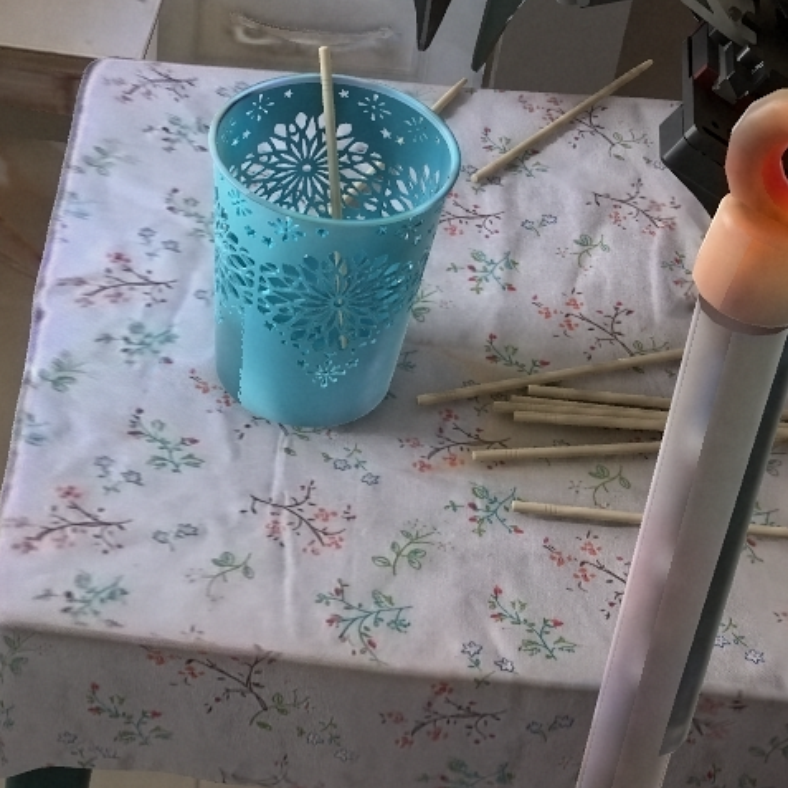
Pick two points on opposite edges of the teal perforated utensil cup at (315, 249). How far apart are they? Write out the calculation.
Actual size ≈ 11.3 cm
Edges: (215, 253), (430, 246)
Size in pixels = sqrt((430 - 215)^2 + (253 - 246)^2) = 215 px
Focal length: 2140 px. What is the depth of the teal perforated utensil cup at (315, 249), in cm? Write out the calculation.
Distance from the camera = focal length * actual size / size in pixels = 2140 * 11.3 / 215 = 112.5 cm
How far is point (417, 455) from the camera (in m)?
1.162
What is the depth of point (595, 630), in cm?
106.8
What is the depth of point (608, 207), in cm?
133.2
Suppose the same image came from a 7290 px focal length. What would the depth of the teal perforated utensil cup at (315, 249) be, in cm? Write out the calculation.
Distance from the camera = focal length * actual size / size in pixels = 7290 * 11.3 / 215 = 383.1 cm
